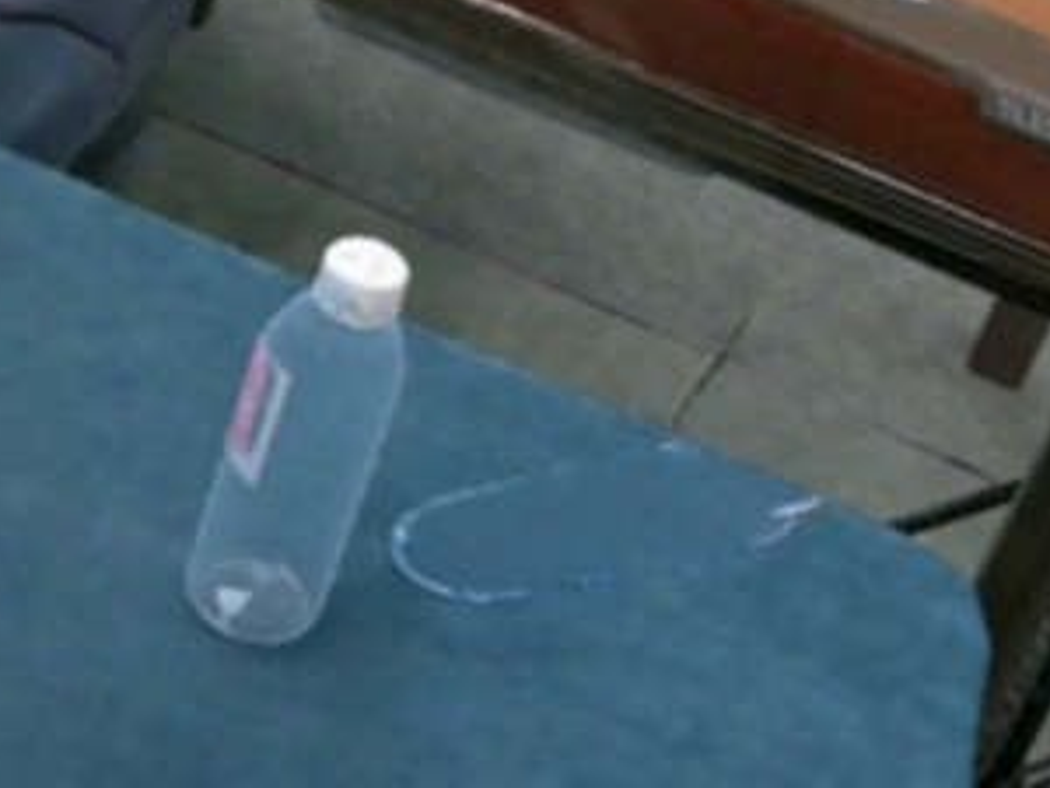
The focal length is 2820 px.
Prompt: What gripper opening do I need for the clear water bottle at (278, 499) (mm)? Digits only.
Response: 54

